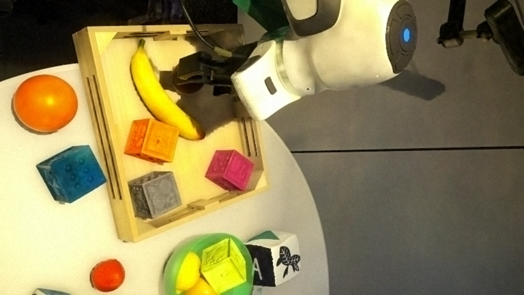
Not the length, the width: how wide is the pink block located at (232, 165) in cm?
7.4 cm
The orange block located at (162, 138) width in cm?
7.4 cm
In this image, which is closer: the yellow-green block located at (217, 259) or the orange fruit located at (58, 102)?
the orange fruit
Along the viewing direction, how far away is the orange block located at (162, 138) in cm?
63.7 cm
